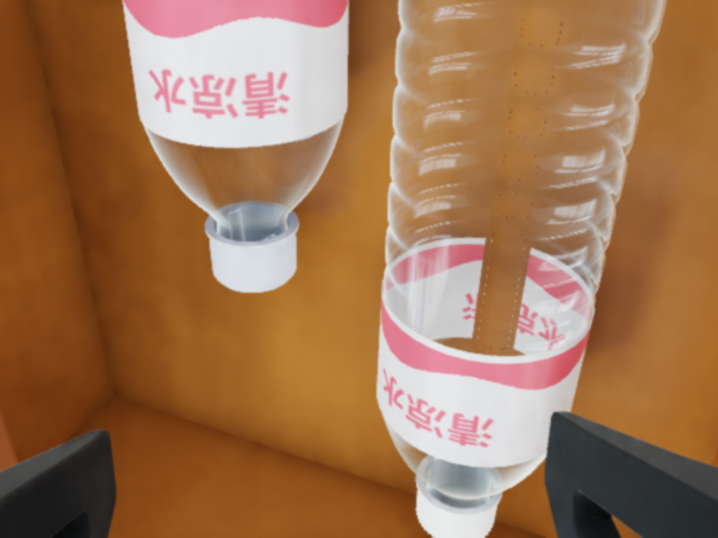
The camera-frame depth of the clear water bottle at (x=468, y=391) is 227 mm.
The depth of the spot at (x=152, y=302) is 357 mm.
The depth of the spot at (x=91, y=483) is 118 mm.
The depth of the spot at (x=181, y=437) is 382 mm.
